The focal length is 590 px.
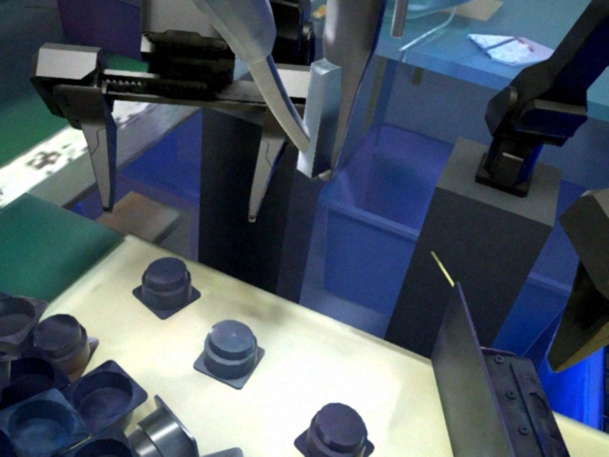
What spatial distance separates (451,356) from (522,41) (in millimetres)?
874

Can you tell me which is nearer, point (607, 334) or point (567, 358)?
point (607, 334)

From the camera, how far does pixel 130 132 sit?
72.6 cm

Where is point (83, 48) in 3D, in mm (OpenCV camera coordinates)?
(-137, -112, 364)

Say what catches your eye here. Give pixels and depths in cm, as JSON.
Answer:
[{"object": "flanged cylinder", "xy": [222, 351], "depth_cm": 43.4}, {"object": "dark angled panel", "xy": [461, 377], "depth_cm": 41.6}, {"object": "small dark container", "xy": [112, 391], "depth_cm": 41.3}]

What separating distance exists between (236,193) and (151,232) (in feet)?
1.386

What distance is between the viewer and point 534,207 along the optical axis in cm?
69.6

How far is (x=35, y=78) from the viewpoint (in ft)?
1.160

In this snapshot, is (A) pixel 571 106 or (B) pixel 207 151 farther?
(B) pixel 207 151

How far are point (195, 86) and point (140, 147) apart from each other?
0.397m

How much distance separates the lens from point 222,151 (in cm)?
80.4

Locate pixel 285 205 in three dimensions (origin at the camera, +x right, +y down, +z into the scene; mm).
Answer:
(-26, -31, 813)

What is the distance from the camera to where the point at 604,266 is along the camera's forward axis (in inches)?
10.43

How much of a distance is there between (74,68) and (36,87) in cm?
3.1

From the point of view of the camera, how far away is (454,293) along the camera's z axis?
1.439 feet

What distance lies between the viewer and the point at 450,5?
104.9 centimetres

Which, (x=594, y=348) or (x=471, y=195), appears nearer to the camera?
(x=594, y=348)

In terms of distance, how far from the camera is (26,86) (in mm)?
837
